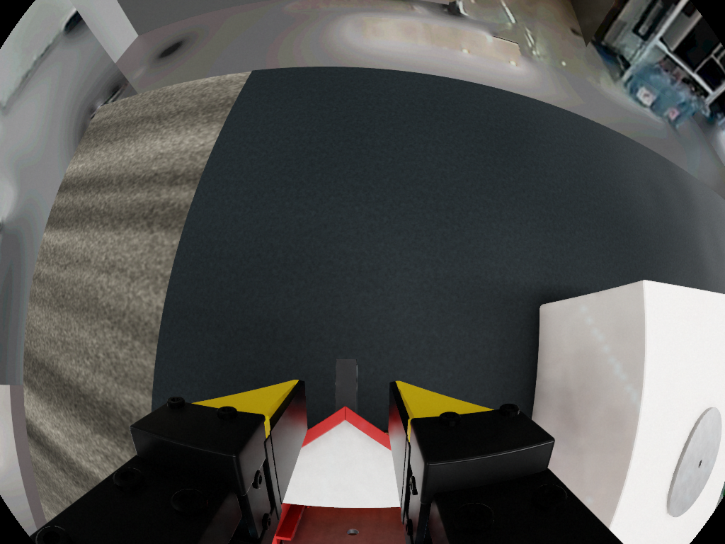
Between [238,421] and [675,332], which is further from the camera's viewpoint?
[675,332]

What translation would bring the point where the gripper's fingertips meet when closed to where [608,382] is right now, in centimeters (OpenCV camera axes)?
(19.3, 4.1, 7.1)

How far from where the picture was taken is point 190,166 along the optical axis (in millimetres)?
324

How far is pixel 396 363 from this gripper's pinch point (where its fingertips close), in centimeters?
19.1

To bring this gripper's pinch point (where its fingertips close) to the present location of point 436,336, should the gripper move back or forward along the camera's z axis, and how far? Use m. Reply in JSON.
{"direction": "forward", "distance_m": 0.188}

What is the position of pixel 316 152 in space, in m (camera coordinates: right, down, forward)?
(-0.054, -0.140, 0.322)

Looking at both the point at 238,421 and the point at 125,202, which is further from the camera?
the point at 125,202

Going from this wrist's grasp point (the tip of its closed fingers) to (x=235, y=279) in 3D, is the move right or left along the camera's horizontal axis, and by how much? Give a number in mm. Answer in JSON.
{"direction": "left", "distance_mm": 127}

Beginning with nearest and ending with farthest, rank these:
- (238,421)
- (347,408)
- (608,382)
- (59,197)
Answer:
(238,421)
(347,408)
(608,382)
(59,197)

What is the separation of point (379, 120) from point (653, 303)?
34.5 cm

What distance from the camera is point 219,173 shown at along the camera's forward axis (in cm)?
31.8

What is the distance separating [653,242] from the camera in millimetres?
298

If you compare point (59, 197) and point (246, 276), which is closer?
point (246, 276)

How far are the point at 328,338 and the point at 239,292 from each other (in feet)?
0.339

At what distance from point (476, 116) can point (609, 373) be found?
1.120ft

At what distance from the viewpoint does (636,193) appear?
31.8cm

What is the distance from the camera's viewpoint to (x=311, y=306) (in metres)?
0.281

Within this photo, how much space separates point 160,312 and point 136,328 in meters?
0.045

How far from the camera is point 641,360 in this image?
0.128 m

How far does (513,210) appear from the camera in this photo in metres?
0.305

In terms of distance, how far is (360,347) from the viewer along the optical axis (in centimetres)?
27.1

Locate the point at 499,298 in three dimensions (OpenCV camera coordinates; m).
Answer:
(0.142, 0.028, 0.281)

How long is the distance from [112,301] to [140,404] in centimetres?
13.7

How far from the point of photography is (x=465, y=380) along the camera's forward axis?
26.3 centimetres

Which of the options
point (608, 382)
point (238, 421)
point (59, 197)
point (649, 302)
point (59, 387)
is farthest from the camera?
point (59, 197)

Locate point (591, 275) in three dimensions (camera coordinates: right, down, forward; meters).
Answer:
(0.284, 0.004, 0.287)

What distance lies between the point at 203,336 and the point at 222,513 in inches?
11.38
